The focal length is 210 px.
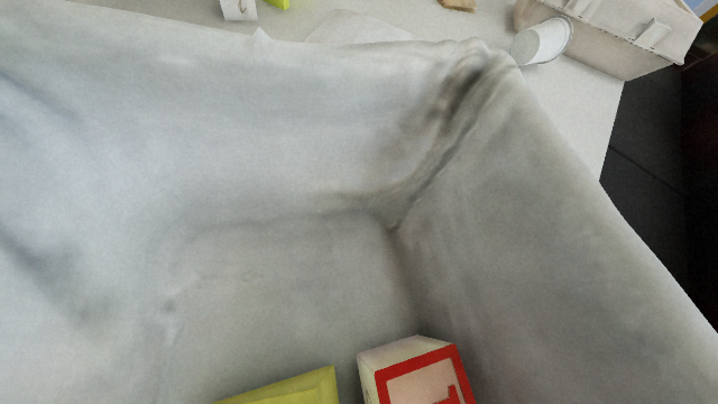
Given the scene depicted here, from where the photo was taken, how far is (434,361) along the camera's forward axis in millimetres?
69

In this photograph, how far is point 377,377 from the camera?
64 millimetres

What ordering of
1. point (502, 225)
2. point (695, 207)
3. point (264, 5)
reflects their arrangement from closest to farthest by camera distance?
point (502, 225), point (264, 5), point (695, 207)

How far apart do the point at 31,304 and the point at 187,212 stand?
1.90 inches

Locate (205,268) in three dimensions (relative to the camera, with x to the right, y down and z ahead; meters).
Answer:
(-0.070, 0.030, 0.095)

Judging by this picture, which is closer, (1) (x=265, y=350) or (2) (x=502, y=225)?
(2) (x=502, y=225)

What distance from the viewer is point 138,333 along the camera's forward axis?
0.07m

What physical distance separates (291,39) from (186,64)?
0.660 ft

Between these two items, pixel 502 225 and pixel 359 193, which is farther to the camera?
pixel 359 193

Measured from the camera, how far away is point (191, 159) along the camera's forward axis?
0.249ft

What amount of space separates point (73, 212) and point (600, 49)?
1.756 feet

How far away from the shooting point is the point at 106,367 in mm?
64

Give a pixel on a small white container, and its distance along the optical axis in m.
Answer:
[557, 36], 0.244 m

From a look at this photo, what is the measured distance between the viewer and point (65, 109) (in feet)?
0.17

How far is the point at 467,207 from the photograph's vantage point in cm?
7.7

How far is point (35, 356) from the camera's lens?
0.163ft

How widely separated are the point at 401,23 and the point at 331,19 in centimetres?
9.5

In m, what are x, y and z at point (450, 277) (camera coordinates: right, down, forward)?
(0.038, 0.032, 0.088)
